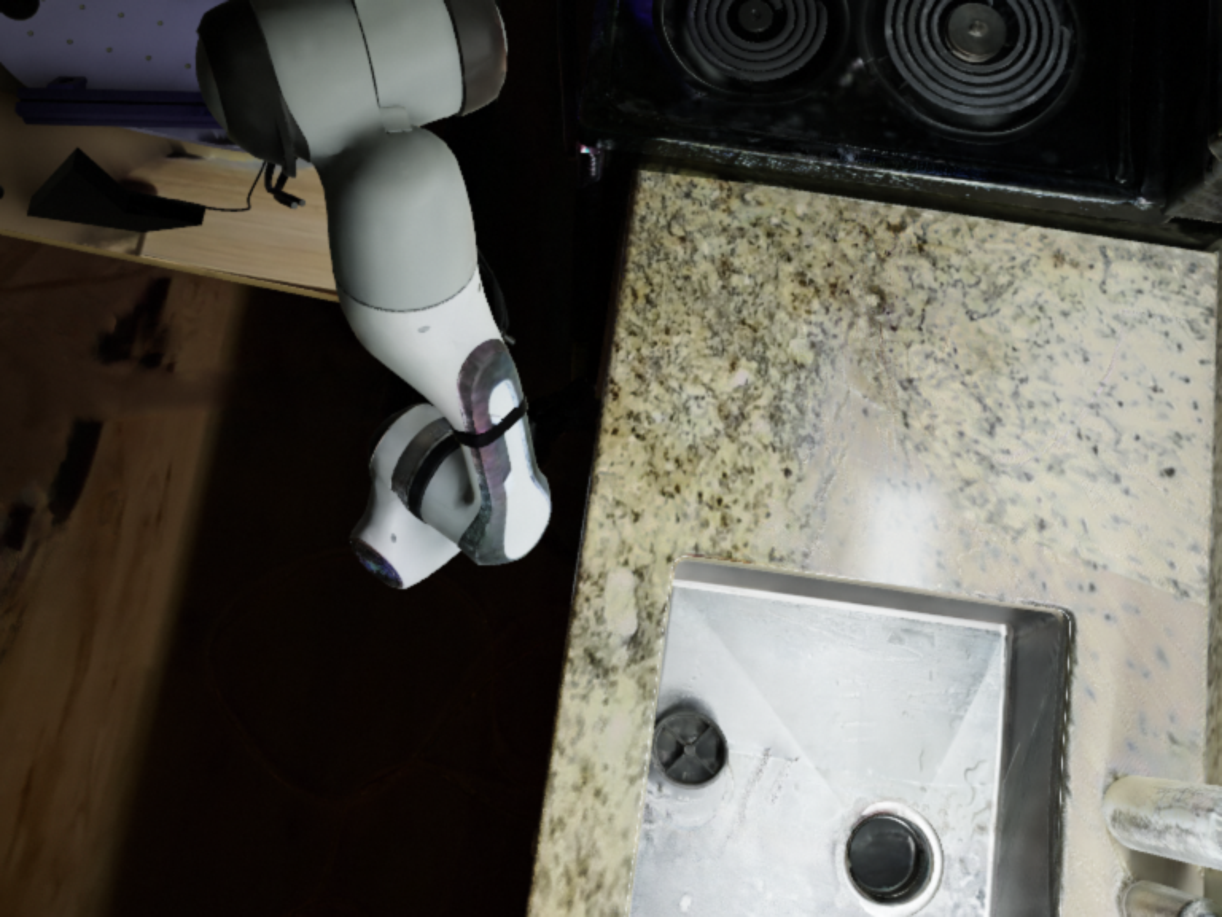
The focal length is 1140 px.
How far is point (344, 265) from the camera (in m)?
0.83
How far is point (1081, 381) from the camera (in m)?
1.15
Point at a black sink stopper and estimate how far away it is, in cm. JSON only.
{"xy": [684, 741], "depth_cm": 119.1}
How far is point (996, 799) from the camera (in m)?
1.20
